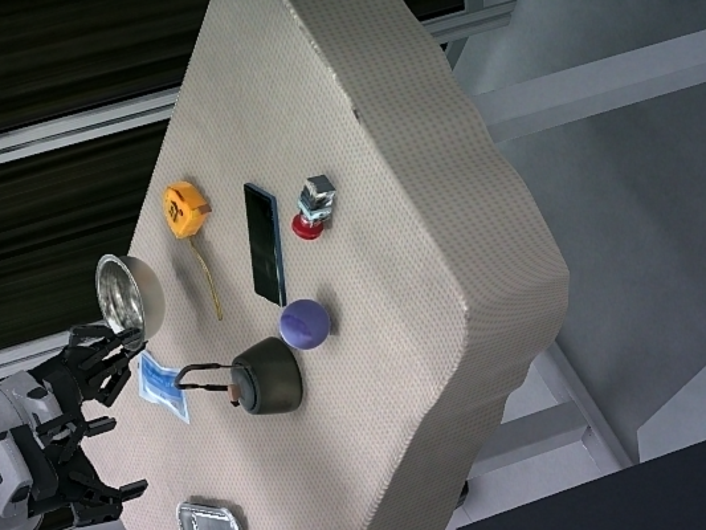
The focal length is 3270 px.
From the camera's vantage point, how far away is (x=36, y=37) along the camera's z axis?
4.569m

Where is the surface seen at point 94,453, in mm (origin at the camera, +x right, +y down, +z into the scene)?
(-394, 288, 4983)

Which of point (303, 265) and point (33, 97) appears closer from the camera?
point (303, 265)

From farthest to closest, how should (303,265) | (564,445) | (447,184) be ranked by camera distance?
(564,445)
(303,265)
(447,184)

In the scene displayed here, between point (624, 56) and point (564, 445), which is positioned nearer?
point (624, 56)

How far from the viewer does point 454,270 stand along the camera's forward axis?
12.643ft

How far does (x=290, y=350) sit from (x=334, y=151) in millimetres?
360

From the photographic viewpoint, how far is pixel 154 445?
477.1cm

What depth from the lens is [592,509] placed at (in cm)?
408.3

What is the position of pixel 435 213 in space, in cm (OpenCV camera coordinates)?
(9.8, -6.1, 389.1)

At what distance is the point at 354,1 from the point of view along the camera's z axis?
13.347 ft

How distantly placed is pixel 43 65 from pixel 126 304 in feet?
1.191

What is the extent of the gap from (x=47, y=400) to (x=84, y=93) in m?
0.528

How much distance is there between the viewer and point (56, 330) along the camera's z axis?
5.138m

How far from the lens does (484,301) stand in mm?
3853

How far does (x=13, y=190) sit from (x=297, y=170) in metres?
0.748

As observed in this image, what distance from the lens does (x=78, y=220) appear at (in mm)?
4903
